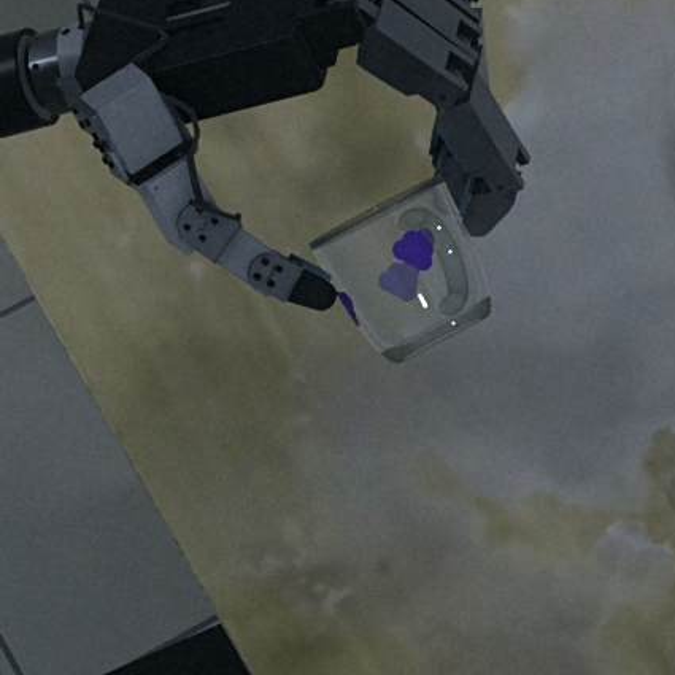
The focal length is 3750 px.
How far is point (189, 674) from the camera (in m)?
2.375
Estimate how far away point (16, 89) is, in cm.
184.2
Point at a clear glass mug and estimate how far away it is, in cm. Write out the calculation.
Position in the image: (435, 264)
Edges: (373, 206), (443, 339)
Apparent size = √((443 - 373)² + (339 - 206)²) = 150 px
True size ≈ 7.3 cm
Distance from the camera = focal length · true size / apparent size = 3750 · 7.3 / 150 = 182.5 cm
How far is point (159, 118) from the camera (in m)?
1.778
